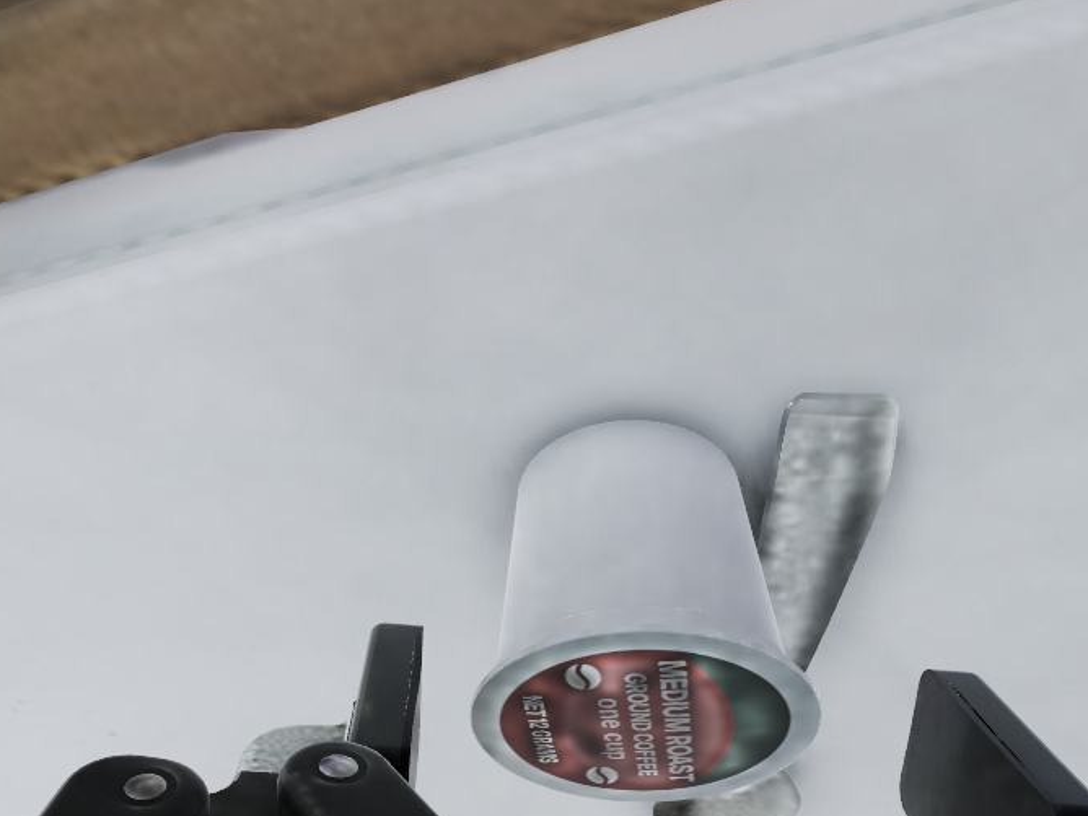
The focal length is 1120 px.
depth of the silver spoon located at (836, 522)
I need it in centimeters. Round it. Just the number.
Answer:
18
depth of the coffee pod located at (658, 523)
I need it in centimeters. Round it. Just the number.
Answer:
16
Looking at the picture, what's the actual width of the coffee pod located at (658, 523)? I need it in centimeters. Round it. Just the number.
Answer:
4
